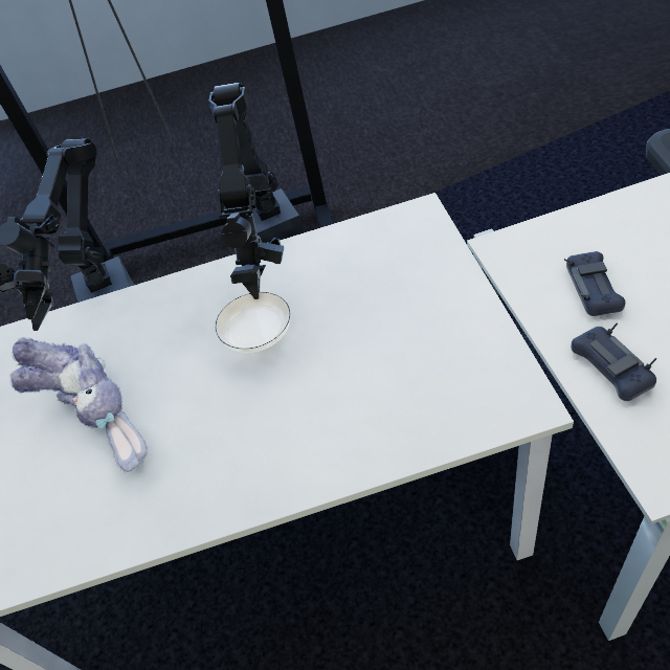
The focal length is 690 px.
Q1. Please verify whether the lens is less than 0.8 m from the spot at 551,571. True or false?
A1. false

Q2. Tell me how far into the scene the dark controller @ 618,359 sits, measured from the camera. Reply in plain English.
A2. Roughly 1.4 m from the viewpoint.

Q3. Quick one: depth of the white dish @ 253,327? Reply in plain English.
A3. 1.6 m.

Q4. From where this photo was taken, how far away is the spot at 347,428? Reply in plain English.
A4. It's roughly 1.5 m from the lens.

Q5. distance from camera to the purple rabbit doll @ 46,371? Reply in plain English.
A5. Maybe 1.6 m.

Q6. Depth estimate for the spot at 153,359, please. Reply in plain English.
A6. About 1.7 m.

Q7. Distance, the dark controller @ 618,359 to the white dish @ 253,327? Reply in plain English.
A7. Looks like 0.8 m.

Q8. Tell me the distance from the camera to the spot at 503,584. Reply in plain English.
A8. Roughly 1.9 m from the viewpoint.

